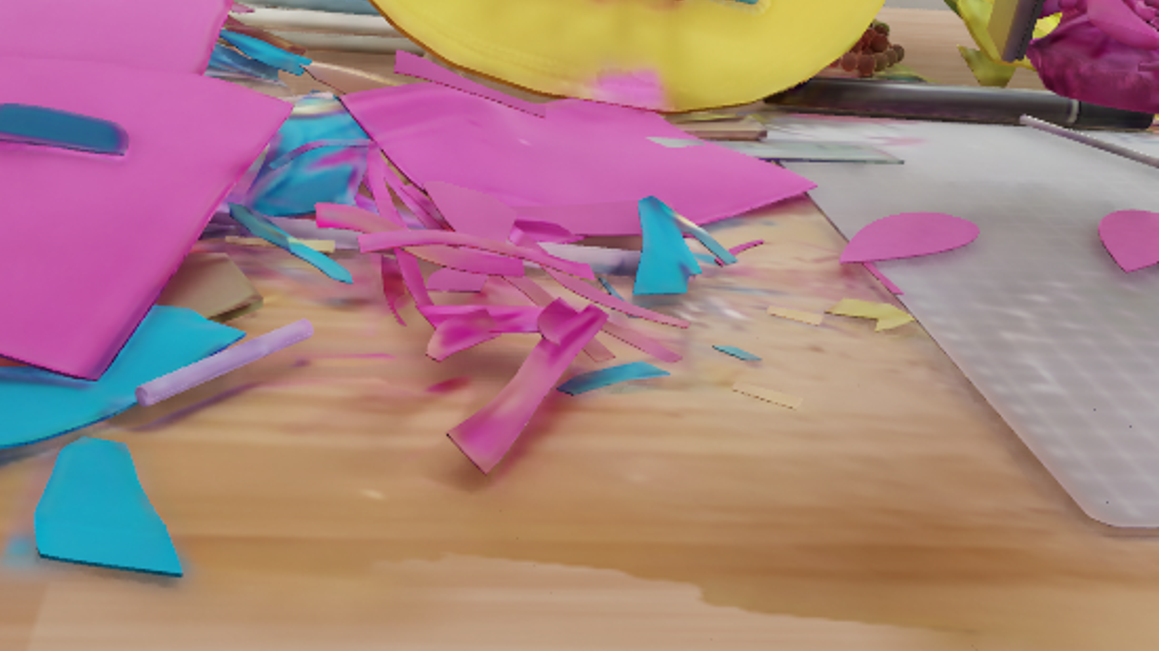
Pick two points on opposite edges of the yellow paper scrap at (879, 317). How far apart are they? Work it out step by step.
Actual span ≈ 2.1 cm
Edges: (826, 310), (911, 322)
Apparent span = √((911 - 826)² + (322 - 310)²) = 86 px
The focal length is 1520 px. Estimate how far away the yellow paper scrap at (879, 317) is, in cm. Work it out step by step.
Depth = focal length · actual span / apparent span = 1520 · 2.1 / 86 = 37.1 cm
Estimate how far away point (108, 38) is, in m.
0.437
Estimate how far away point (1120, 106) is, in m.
0.440
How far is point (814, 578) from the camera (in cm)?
26.7
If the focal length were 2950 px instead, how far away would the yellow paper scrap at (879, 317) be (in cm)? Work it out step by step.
Depth = focal length · actual span / apparent span = 2950 · 2.1 / 86 = 72.0 cm
